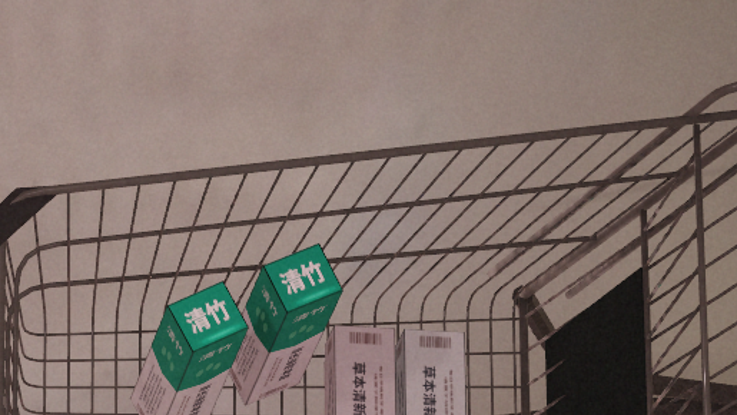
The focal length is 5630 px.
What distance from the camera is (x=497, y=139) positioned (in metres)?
4.598

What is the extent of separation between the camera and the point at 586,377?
4.804 m

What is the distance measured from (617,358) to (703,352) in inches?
8.93

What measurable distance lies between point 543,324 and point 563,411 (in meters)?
0.171

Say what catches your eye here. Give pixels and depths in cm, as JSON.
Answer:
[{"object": "grey metal shopping cart", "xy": [613, 388], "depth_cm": 475.3}]

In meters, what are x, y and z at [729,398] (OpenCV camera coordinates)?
(0.337, 0.178, 5.259)

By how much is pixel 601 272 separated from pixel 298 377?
0.280 metres

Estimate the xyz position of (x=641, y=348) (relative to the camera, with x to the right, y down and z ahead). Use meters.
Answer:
(0.229, 0.118, 4.716)

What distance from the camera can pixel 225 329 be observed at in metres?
4.637

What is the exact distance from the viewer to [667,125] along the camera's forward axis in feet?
15.064

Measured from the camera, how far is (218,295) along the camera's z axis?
4.647 metres

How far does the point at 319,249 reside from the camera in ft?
15.353

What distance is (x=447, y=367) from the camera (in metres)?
4.805

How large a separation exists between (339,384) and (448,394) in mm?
94

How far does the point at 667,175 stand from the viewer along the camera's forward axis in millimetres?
4700
